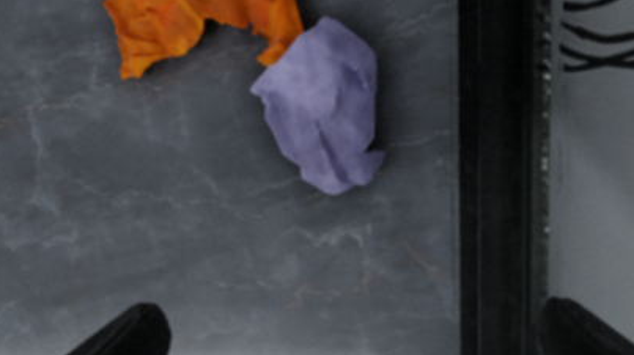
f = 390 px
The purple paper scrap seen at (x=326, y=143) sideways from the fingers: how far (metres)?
0.010 to the left
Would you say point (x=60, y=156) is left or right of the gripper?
left
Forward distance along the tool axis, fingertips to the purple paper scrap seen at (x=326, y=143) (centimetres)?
7.5
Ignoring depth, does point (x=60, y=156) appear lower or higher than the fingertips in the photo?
higher
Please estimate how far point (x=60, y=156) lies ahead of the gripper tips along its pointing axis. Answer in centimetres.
9.1
